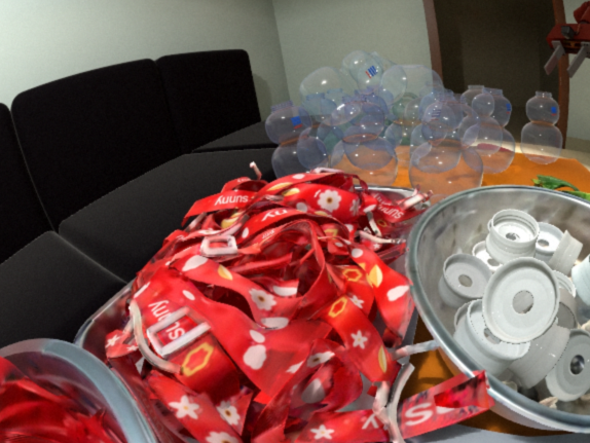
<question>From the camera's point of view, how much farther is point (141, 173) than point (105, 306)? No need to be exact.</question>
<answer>Roughly 69 centimetres farther from the camera.</answer>
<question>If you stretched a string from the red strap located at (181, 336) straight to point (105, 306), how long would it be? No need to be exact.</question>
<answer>About 16 centimetres, straight-line.</answer>
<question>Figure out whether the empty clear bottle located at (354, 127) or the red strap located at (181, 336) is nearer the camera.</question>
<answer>The red strap.</answer>
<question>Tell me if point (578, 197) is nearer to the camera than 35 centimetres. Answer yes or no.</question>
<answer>Yes.</answer>
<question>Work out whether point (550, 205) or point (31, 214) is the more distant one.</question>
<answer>Point (31, 214) is the more distant one.</answer>
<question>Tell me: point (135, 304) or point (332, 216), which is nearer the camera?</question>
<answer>Going with point (135, 304).</answer>
